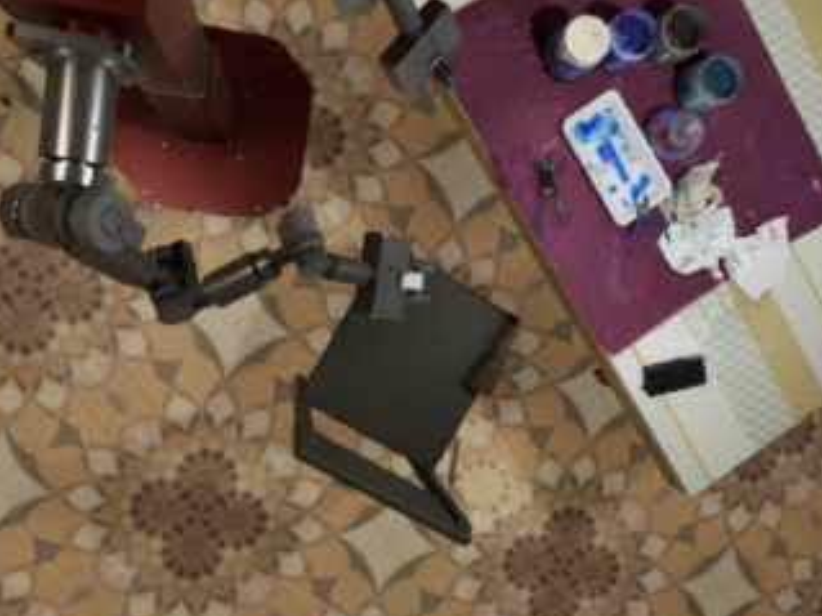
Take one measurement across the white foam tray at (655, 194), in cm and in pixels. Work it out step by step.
Actual size ≈ 26.3 cm
Opposite edges: (587, 105), (643, 203)
Size in the image = √((643 - 587)² + (203 - 105)²) = 113 px
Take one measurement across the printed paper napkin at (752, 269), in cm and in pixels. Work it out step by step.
Actual size ≈ 14.4 cm
Opposite edges: (740, 237), (761, 293)
Size in the image = √((761 - 740)² + (293 - 237)²) = 60 px
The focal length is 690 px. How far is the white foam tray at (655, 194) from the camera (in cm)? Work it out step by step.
Depth = focal length · actual size / size in the image = 690 · 26.3 / 113 = 160.6 cm
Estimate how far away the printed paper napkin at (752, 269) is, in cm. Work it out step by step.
Depth = focal length · actual size / size in the image = 690 · 14.4 / 60 = 165.6 cm
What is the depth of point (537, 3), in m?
1.557
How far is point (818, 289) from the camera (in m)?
1.718
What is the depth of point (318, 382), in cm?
188.4
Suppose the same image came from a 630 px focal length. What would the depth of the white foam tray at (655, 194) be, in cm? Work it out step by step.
Depth = focal length · actual size / size in the image = 630 · 26.3 / 113 = 146.6 cm
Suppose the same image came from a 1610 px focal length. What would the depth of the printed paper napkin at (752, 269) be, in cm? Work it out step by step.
Depth = focal length · actual size / size in the image = 1610 · 14.4 / 60 = 386.4 cm
